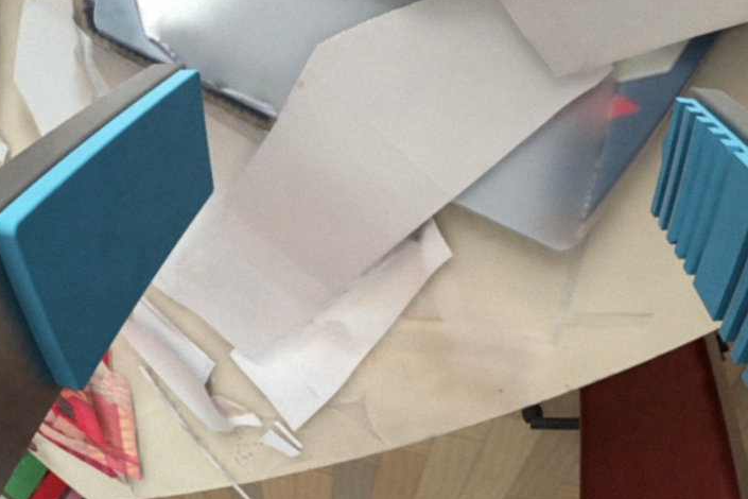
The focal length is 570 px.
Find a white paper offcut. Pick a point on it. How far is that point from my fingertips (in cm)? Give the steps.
Where the fingertips would meet: at (435, 140), depth: about 8.6 cm
White paper offcut: at (379, 80), depth: about 18.1 cm
Ahead = object depth - fingertip depth = 18.1 - 8.6 = 9.5 cm
Right of the fingertips: about -1.6 cm
Down from the fingertips: about -2.6 cm
Total distance = sqrt(ahead^2 + right^2 + down^2) = sqrt(9.5^2 + (-1.6)^2 + (-2.6)^2) = 10.0 cm
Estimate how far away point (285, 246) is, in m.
0.228
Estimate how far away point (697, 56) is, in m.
0.159
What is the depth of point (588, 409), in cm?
49.2
